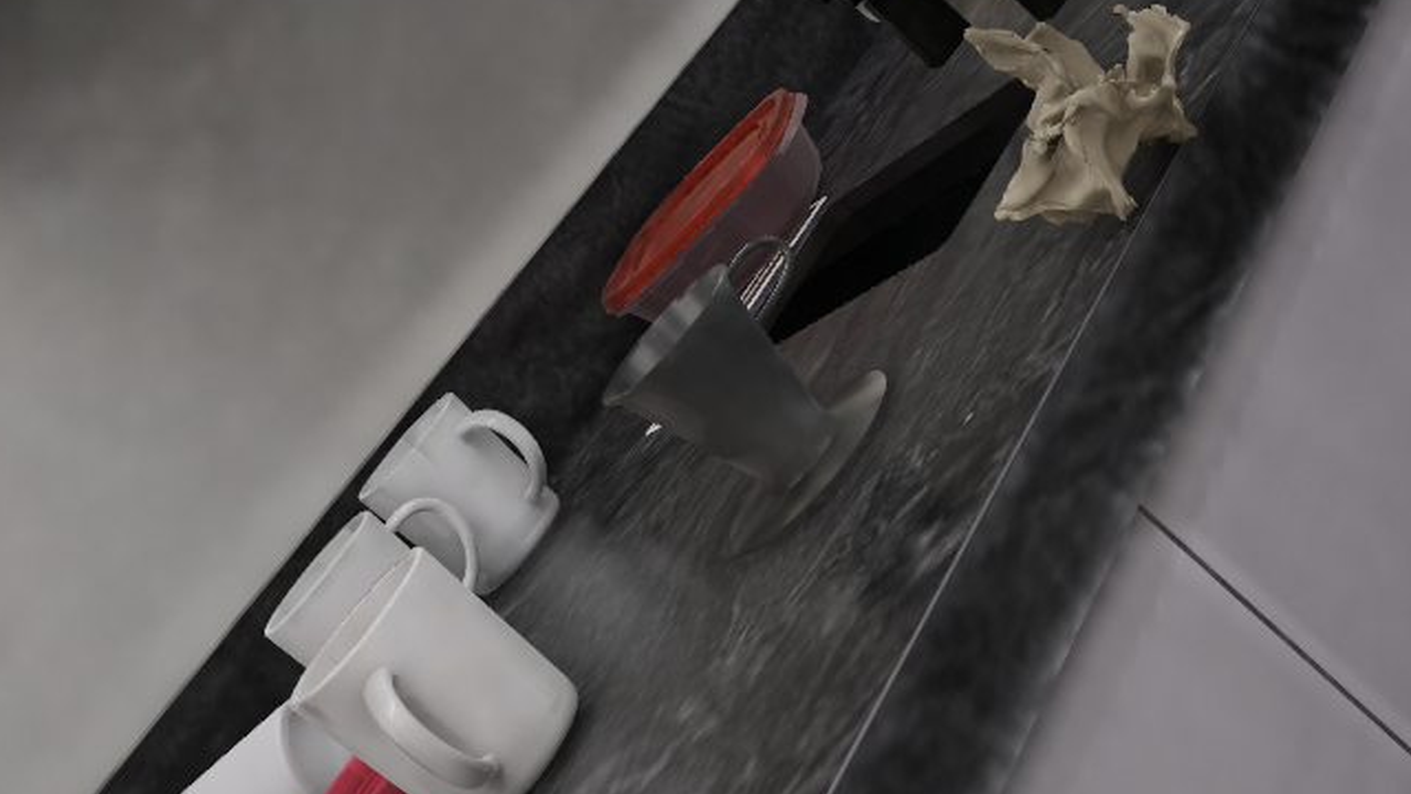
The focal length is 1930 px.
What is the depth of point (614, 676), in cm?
77.4
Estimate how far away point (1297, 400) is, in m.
0.682
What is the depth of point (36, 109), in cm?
113.8
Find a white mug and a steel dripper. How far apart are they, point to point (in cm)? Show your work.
White mug: pixel (444, 733), depth: about 73.9 cm
Steel dripper: pixel (673, 384), depth: about 72.9 cm
Difference in the image plane: about 16.1 cm
Depth difference = 73.9 - 72.9 = 1.0 cm
Total distance = sqrt(difference in the image plane^2 + depth difference^2) = sqrt(16.1^2 + 1.0^2) = 16.1 cm
